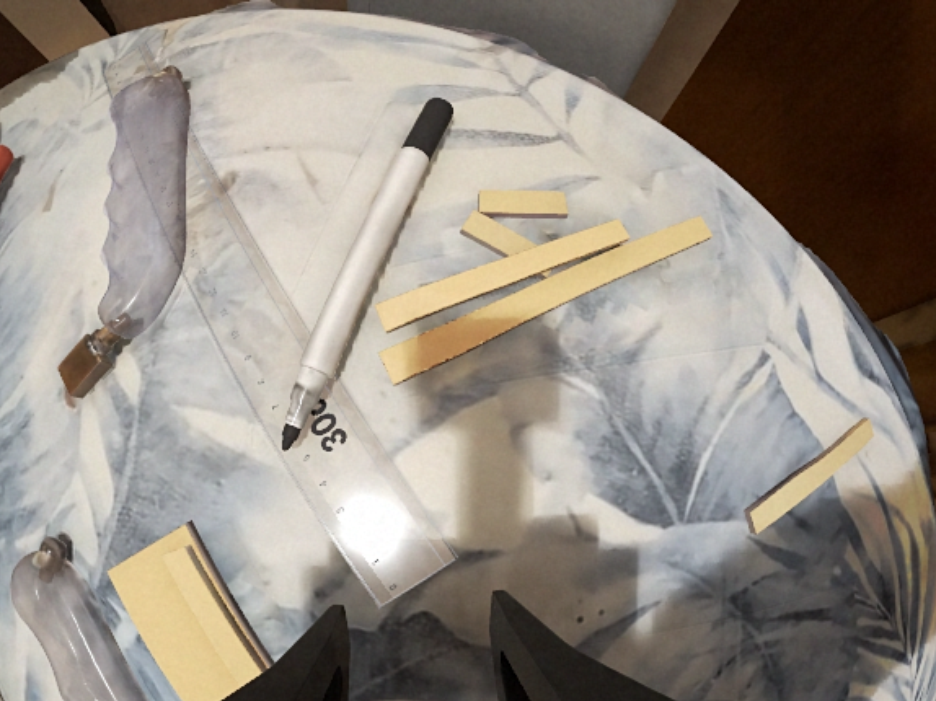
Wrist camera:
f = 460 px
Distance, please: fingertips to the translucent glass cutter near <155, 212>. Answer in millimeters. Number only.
159
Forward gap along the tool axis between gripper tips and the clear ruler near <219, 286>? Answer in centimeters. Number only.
7.9
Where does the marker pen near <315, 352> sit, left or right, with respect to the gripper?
left
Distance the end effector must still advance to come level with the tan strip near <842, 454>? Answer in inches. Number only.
1.7
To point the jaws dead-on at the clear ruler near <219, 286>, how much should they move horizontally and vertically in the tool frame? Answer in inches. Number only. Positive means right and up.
(-2.8, 2.9)
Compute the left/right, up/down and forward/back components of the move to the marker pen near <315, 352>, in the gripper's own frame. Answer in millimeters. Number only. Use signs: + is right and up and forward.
(-30, 53, 55)
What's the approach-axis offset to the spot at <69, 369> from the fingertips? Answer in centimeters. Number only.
6.0
